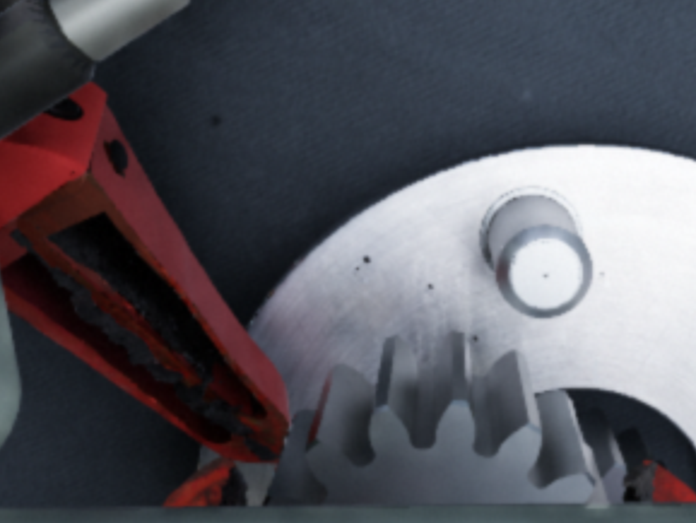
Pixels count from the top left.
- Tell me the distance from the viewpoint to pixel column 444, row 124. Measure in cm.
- Roughly 19 centimeters
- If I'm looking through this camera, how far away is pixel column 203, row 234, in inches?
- Roughly 8 inches
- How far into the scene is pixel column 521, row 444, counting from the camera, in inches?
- Roughly 5 inches
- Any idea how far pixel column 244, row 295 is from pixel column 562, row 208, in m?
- Roughly 0.06 meters
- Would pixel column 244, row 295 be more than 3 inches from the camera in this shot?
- Yes
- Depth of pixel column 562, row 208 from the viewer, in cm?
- Roughly 18 centimeters
